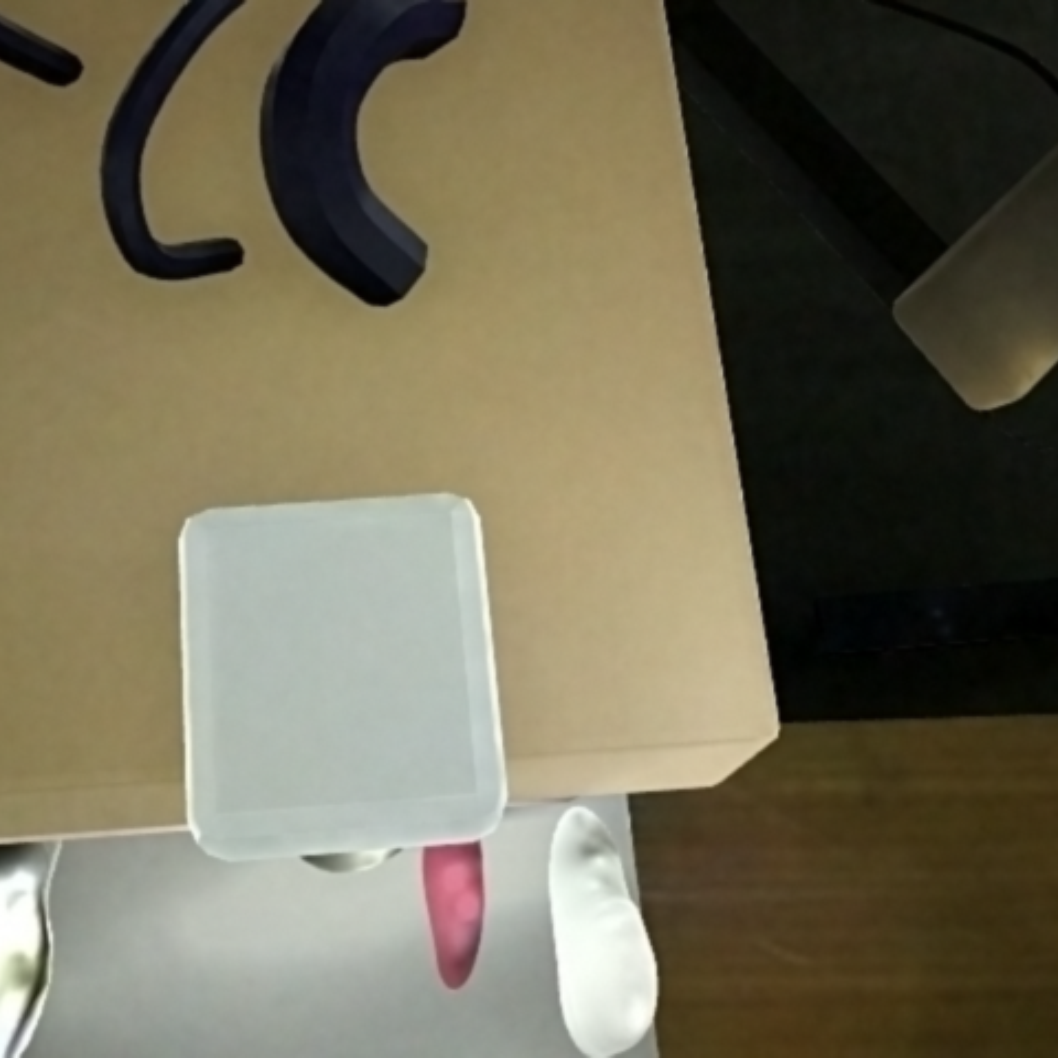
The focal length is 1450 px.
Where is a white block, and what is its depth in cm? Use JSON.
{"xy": [287, 675], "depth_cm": 18.2}
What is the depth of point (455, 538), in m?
0.189
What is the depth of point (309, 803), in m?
0.177
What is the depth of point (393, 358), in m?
0.218
